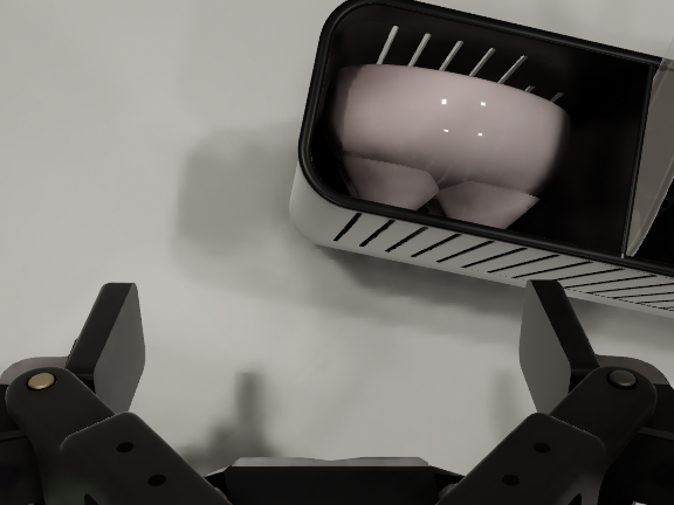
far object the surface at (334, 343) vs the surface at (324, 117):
the surface at (334, 343)
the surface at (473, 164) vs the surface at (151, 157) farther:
the surface at (151, 157)
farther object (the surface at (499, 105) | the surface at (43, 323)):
the surface at (43, 323)
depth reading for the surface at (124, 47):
339 millimeters
